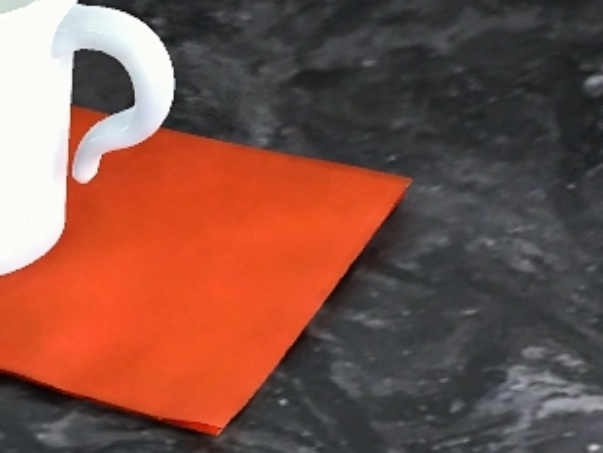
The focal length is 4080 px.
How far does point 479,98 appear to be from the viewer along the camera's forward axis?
1.193 meters

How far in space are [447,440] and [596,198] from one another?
0.418 feet

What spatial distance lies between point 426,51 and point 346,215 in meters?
0.105

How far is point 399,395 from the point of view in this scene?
1.065m

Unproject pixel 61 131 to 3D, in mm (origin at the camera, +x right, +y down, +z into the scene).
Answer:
(-64, -25, 1096)

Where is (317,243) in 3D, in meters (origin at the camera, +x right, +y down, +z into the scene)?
(0.004, 0.005, 1.116)

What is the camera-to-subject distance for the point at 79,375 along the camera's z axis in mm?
1063

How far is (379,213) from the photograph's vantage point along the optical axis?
1.127 m

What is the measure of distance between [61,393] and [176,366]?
0.103 feet

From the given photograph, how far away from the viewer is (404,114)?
46.64 inches

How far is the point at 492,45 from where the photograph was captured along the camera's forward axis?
122.0cm

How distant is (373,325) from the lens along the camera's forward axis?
42.99 inches

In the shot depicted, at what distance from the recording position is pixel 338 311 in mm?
1097

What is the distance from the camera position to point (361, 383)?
3.506 feet

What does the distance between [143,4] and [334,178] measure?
120 millimetres

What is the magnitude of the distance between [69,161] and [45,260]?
51 millimetres

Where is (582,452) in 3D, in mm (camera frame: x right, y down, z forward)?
(72, 58, 1046)
